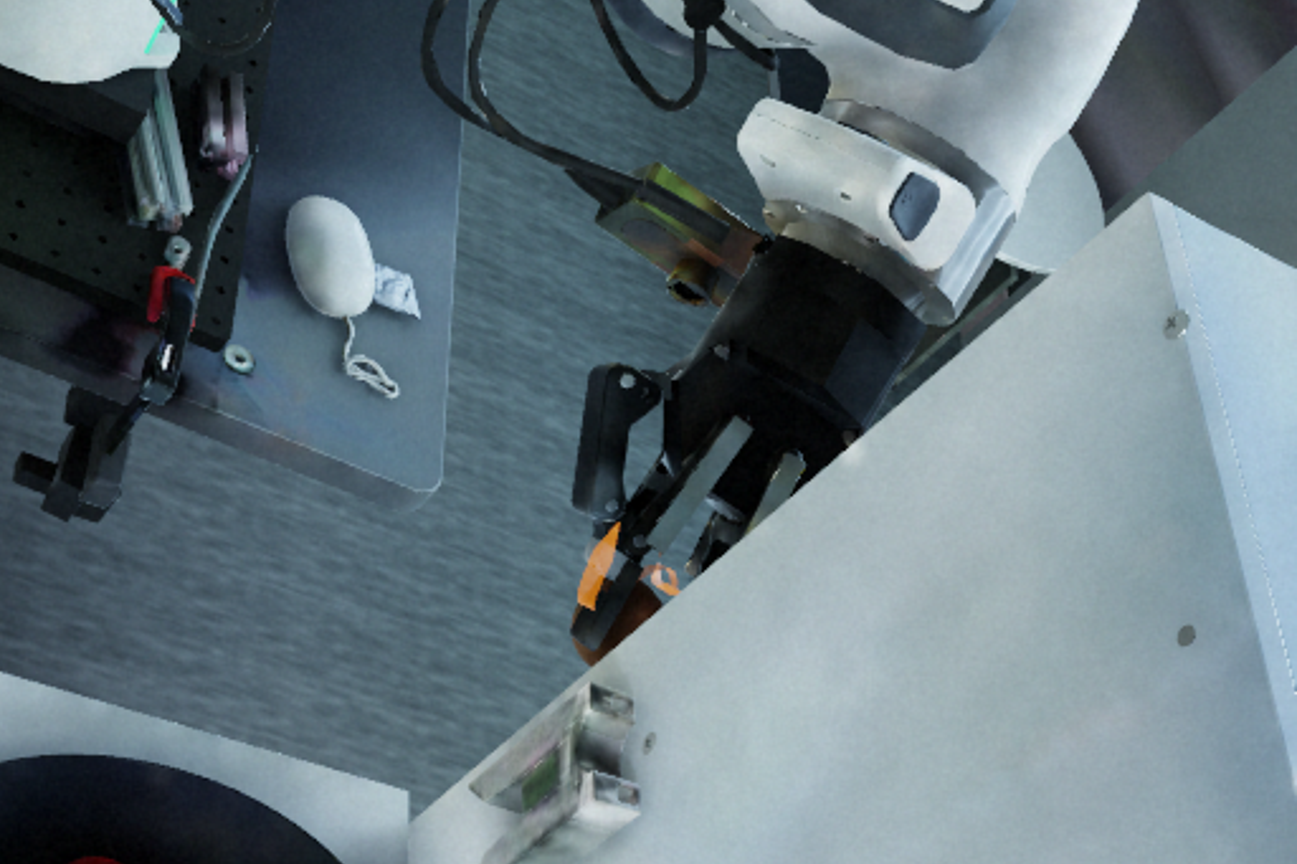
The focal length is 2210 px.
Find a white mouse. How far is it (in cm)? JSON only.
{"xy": [320, 231], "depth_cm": 137.2}
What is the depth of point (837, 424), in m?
0.855
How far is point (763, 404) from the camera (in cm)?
85.1
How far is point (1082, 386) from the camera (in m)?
0.562
